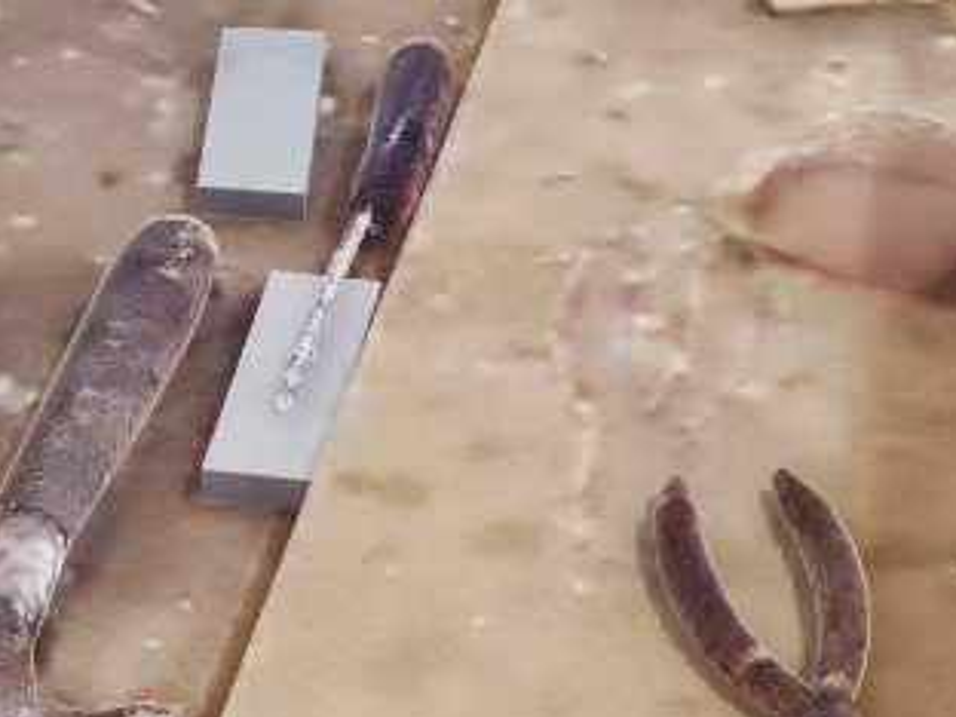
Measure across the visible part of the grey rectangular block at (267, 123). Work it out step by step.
Physical size: about 3.6 cm
Edge pixels: (208, 116), (315, 129)
Size in the image = sqrt((315 - 208)^2 + (129 - 116)^2) = 108 px
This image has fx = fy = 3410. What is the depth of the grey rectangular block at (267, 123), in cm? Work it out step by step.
Distance = focal length * physical size / size in the image = 3410 * 3.6 / 108 = 113.7 cm
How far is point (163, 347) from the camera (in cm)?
100.3
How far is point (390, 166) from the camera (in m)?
1.077
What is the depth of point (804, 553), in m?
0.913
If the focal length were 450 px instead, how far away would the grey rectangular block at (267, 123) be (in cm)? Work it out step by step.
Distance = focal length * physical size / size in the image = 450 * 3.6 / 108 = 15.0 cm
